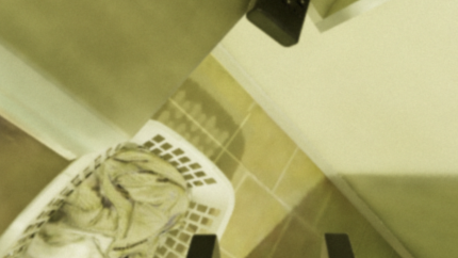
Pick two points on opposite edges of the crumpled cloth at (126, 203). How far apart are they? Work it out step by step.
Real span ≈ 25.0 cm
Edge pixels: (103, 185), (168, 236)
Apparent span = √((168 − 103)² + (236 − 185)²) = 83 px
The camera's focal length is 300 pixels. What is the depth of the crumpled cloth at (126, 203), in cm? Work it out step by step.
Depth = focal length × real span / apparent span = 300 × 25.0 / 83 = 90.4 cm
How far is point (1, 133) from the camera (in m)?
0.77
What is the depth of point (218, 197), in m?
0.91
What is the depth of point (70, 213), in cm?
78.4
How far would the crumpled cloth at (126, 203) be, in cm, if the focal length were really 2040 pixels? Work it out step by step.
Depth = focal length × real span / apparent span = 2040 × 25.0 / 83 = 614.5 cm
